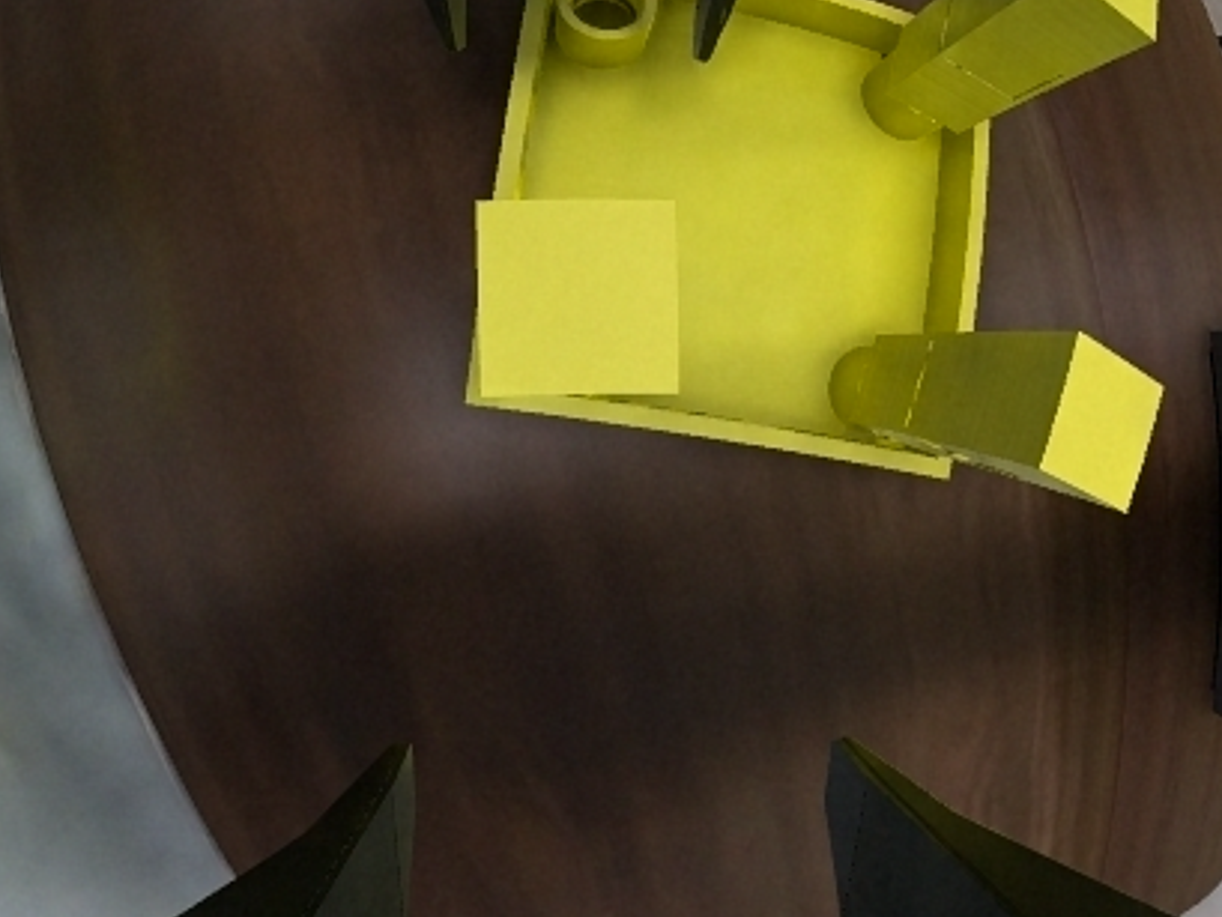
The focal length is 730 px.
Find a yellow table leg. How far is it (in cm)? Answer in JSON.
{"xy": [596, 258], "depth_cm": 10.2}
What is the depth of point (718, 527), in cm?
25.6
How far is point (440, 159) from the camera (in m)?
0.225
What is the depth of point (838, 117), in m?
0.218
